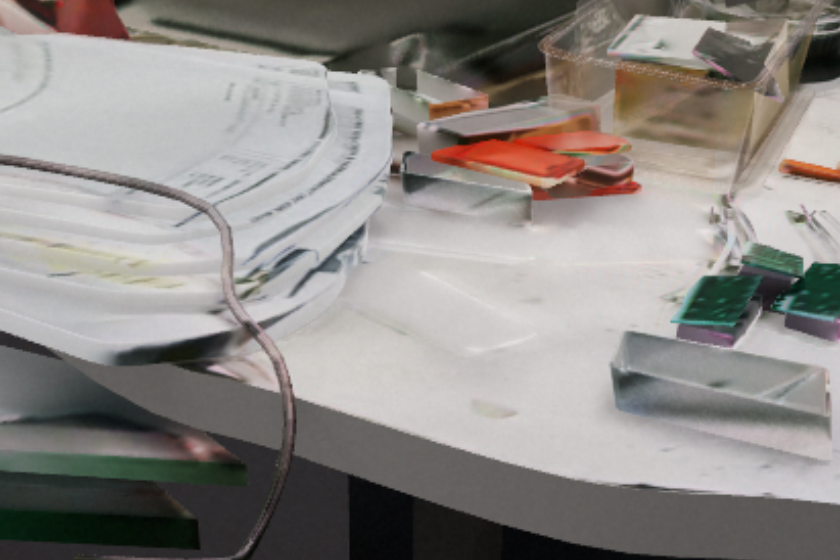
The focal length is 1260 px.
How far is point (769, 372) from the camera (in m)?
0.431
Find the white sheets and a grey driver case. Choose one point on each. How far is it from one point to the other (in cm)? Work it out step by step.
White sheets: at (56, 219), depth: about 50.8 cm
Grey driver case: at (671, 366), depth: about 44.5 cm
Difference in the image plane: about 23.8 cm
Depth difference = 50.8 - 44.5 = 6.3 cm
Distance = sqrt(difference in the image plane^2 + depth difference^2) = sqrt(23.8^2 + 6.3^2) = 24.6 cm
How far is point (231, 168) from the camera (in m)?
0.541
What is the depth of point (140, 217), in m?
0.509
